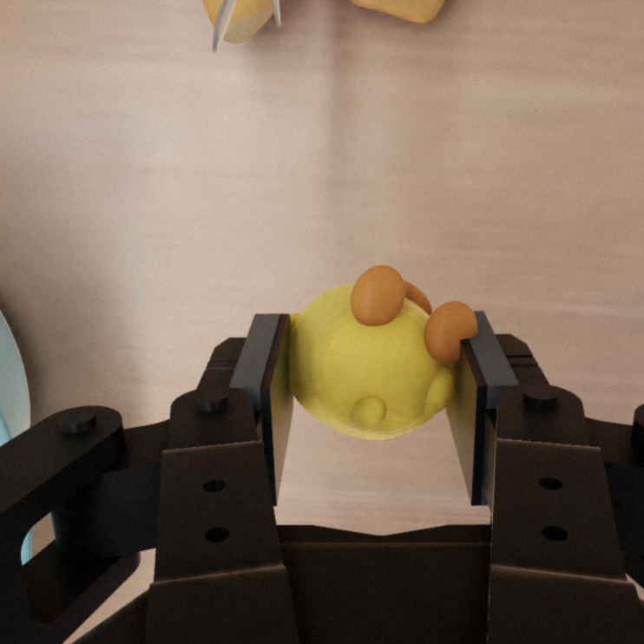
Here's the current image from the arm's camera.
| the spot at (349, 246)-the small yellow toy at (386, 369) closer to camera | The small yellow toy at (386, 369). |
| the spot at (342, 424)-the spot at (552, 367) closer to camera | The spot at (342, 424). |
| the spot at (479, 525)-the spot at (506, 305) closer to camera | The spot at (479, 525). |
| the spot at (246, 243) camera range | 0.306 m. |
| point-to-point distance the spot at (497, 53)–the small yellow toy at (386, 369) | 0.180 m. |
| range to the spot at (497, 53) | 0.275 m. |
